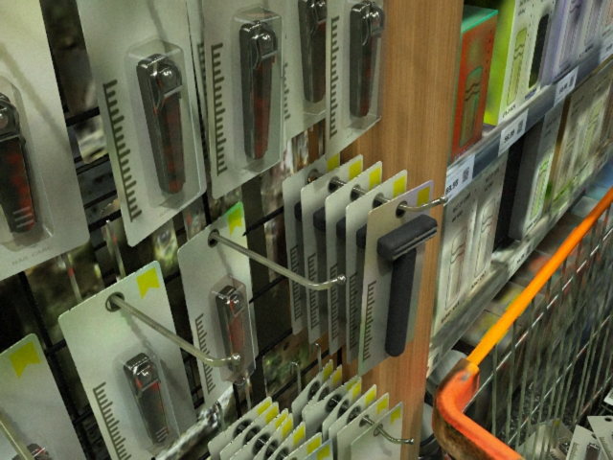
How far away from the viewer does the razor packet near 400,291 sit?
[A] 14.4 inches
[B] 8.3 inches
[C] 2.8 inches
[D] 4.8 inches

A

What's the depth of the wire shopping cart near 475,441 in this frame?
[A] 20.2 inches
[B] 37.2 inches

A

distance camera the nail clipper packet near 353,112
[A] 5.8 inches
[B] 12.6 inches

B

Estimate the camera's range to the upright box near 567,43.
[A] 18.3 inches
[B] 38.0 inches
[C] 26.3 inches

B

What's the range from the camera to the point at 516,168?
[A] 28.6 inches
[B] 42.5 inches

B

